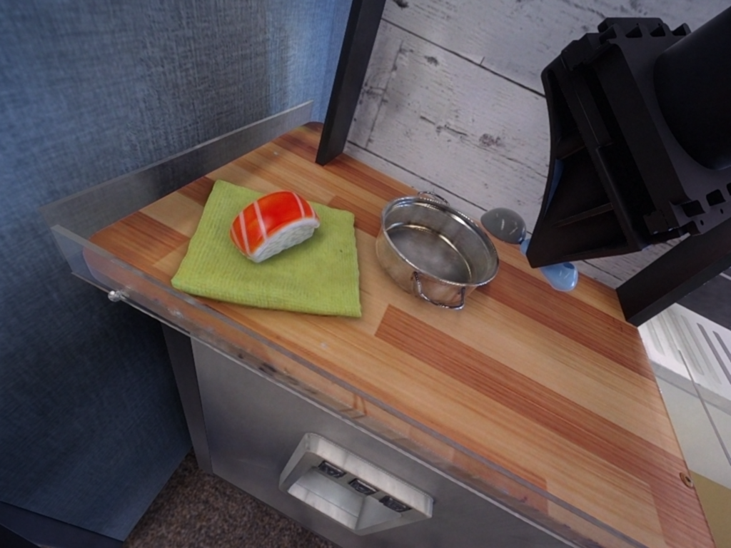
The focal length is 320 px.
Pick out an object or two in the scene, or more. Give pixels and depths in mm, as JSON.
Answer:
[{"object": "silver metal vessel", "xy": [455, 259], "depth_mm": 272}, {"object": "green folded cloth", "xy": [298, 272], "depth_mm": 198}]

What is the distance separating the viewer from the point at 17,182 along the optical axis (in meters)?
0.164

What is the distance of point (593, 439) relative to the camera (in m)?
0.194

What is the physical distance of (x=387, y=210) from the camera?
0.810ft

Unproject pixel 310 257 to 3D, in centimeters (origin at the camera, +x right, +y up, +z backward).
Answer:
(-3.6, 1.1, -21.0)

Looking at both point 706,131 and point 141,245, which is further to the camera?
point 141,245

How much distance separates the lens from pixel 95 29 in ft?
0.551

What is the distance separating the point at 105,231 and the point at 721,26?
0.295m

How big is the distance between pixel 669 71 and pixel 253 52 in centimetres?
30.1

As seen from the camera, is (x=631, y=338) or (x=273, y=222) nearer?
(x=273, y=222)

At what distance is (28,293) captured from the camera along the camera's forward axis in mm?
193

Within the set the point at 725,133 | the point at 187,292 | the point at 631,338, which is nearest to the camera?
the point at 725,133

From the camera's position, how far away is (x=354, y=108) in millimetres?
304

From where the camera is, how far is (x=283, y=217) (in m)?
0.186

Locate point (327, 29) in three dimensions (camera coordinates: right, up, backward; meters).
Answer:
(-0.047, 0.304, -0.393)

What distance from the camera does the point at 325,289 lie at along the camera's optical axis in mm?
197

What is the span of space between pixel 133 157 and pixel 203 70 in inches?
3.44

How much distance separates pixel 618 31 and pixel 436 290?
0.150 metres
